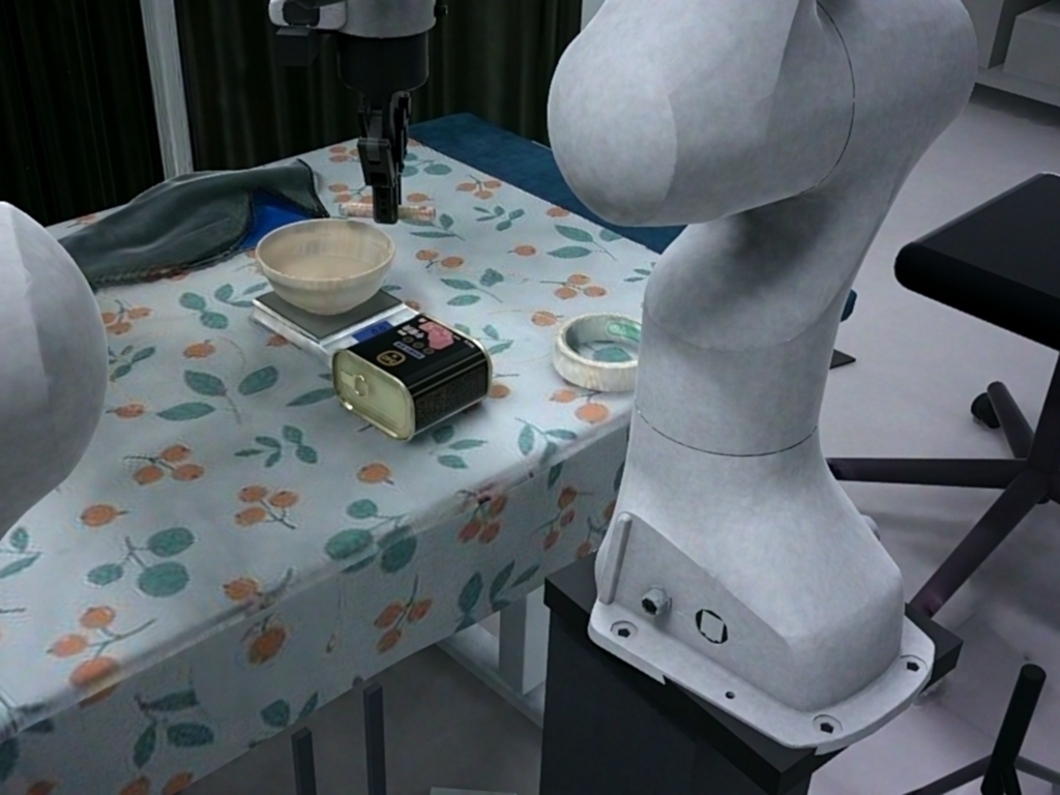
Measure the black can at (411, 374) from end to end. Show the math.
True size ≈ 12.1 cm
Endpoints: (345, 408), (480, 341)
Size in pixels = √((480 − 345)² + (408 − 341)²) = 151 px
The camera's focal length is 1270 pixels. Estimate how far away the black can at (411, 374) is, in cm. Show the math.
Depth = focal length × true size ÷ size in pixels = 1270 × 12.1 ÷ 151 = 101.8 cm
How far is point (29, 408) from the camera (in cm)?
37.8
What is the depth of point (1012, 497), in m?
1.944
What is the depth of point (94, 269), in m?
1.173
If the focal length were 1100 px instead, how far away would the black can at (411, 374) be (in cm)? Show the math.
Depth = focal length × true size ÷ size in pixels = 1100 × 12.1 ÷ 151 = 88.1 cm
